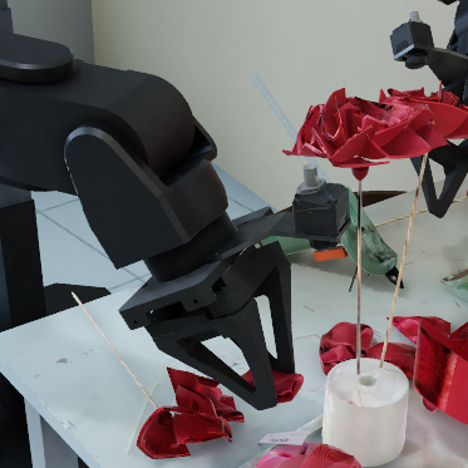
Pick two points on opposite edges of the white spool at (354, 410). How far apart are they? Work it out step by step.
Physical span ≈ 5.9 cm
Edges: (323, 408), (406, 415)
Span in pixels = √((406 − 323)² + (415 − 408)²) = 83 px
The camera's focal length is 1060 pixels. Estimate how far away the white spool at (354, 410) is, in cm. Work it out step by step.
Depth = focal length × physical span / span in pixels = 1060 × 5.9 / 83 = 75.3 cm
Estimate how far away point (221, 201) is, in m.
0.604
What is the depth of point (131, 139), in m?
0.570
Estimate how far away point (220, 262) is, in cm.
59.2
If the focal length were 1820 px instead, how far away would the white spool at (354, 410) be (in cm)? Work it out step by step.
Depth = focal length × physical span / span in pixels = 1820 × 5.9 / 83 = 129.4 cm
